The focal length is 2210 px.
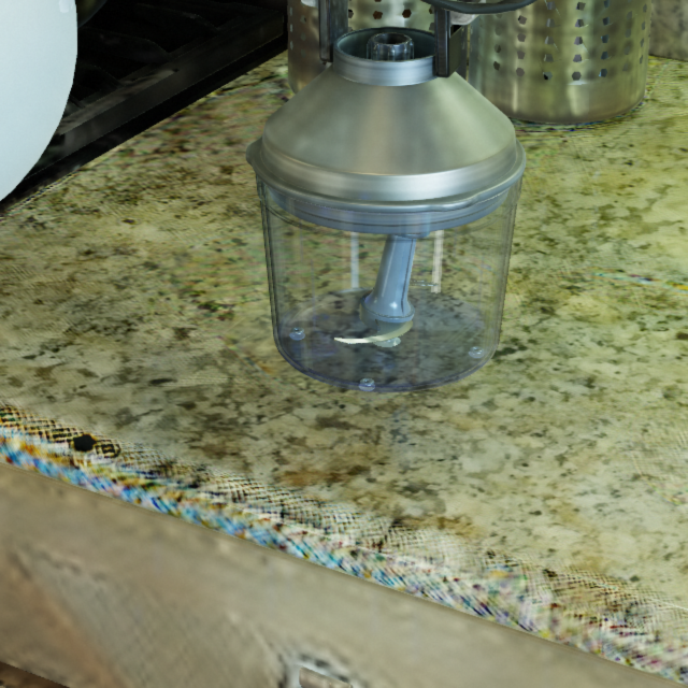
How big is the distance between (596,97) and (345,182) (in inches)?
16.37

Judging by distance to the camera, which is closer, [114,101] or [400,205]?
[400,205]

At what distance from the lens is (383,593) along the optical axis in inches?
40.63

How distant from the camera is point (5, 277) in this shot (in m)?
1.23

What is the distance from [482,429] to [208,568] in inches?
5.93

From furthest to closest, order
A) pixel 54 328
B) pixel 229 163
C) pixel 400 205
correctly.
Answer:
pixel 229 163 → pixel 54 328 → pixel 400 205

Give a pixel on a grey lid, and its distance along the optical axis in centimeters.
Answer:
(442,161), 104.8 centimeters

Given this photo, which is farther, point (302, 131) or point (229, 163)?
point (229, 163)

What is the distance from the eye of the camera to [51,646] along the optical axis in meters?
1.17

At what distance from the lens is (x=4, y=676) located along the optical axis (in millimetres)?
1210

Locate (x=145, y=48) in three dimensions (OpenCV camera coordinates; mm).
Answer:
(-132, -197, 1474)

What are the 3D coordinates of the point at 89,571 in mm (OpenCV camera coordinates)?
(-130, 116, 1129)

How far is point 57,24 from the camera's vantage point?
58.4cm

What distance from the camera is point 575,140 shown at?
1.41 metres

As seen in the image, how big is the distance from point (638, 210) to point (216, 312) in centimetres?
27.8

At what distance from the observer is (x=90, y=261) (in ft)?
4.09

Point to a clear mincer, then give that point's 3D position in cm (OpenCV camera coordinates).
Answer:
[367,320], at (1.1, -1.1, 107.6)

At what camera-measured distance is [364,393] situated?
111.0 cm

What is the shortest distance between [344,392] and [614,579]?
20.6cm
